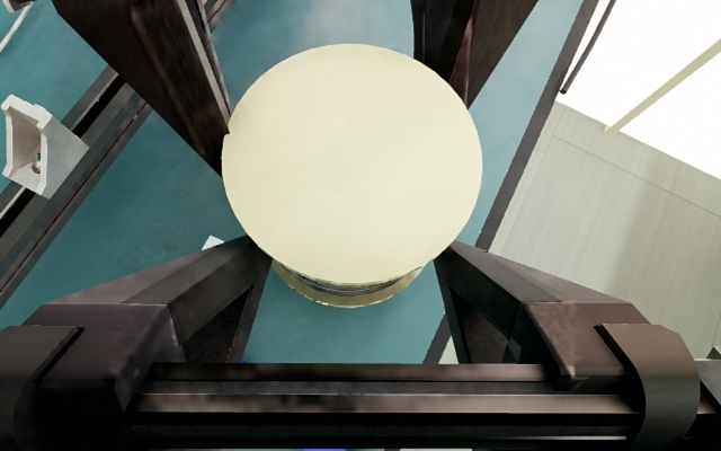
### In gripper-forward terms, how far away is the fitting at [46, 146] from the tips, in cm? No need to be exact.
The forward distance from the fingertips along the tool axis to the fitting at [46, 146] is 3 centimeters.

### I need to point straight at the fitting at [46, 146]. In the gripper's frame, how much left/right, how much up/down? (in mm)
To line the gripper up with the fitting at [46, 146] in its own frame, it should move 120 millimeters to the left and 25 millimeters up.

